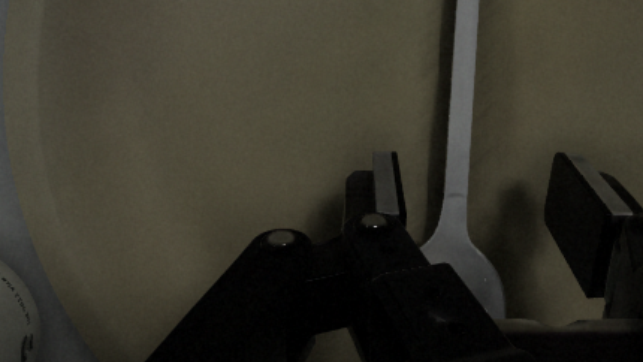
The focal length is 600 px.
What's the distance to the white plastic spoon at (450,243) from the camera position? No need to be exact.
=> about 18 cm
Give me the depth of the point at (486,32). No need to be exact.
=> about 17 cm
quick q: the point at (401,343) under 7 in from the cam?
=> yep
